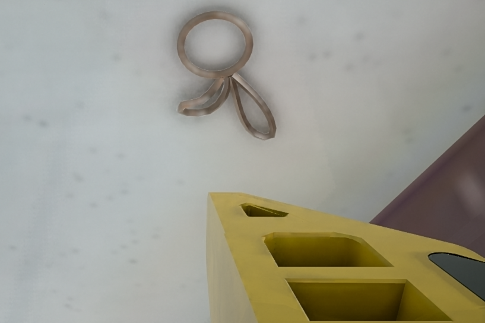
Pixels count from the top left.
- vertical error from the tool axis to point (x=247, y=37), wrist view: 7 mm up
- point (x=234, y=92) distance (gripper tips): 75 mm
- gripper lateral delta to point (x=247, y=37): 31 mm to the right
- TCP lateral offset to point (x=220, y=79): 25 mm to the right
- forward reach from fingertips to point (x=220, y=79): 68 mm
